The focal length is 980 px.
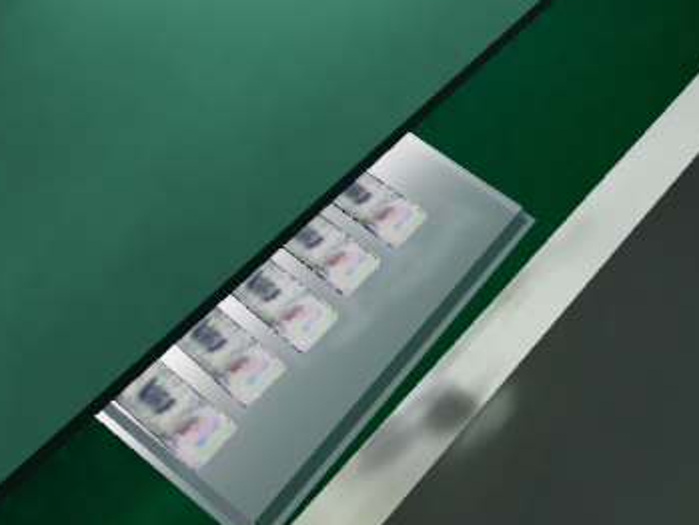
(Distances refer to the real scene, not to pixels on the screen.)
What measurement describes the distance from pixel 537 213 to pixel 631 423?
0.910 feet

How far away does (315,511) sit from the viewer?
100.4cm

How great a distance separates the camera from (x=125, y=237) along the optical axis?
1.909 feet

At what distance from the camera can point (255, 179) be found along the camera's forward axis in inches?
23.67

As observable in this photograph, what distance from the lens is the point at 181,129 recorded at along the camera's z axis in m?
0.619

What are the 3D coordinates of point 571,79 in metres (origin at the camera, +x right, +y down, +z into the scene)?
(0.296, -0.244, 1.275)

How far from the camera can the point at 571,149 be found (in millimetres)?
1221

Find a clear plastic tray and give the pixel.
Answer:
[259,495]

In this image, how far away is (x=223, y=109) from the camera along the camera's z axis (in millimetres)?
626

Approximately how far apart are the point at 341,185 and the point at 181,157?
0.100 meters

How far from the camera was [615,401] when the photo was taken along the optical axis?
105.9 centimetres

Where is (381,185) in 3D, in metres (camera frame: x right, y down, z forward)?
(0.038, -0.091, 1.144)

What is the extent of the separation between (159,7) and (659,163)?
2.464 feet

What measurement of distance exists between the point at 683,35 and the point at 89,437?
0.923 m

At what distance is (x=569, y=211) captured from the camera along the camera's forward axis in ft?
3.863

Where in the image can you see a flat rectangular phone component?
[155,391]
